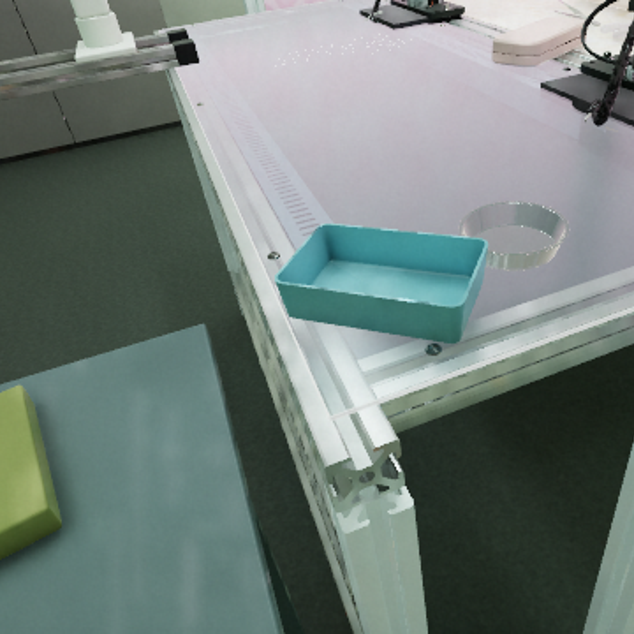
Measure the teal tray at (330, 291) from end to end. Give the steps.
Actual span ≈ 12.4 cm
Edges: (283, 264), (478, 292)
Span in pixels = √((478 - 283)² + (292 - 264)²) = 197 px
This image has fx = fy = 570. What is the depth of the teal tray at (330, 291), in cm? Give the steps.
Depth = focal length × actual span / span in pixels = 570 × 12.4 / 197 = 35.9 cm
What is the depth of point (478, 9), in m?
1.085
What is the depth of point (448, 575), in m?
1.006
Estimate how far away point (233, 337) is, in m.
1.595
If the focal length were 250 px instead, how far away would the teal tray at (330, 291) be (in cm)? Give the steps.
Depth = focal length × actual span / span in pixels = 250 × 12.4 / 197 = 15.7 cm
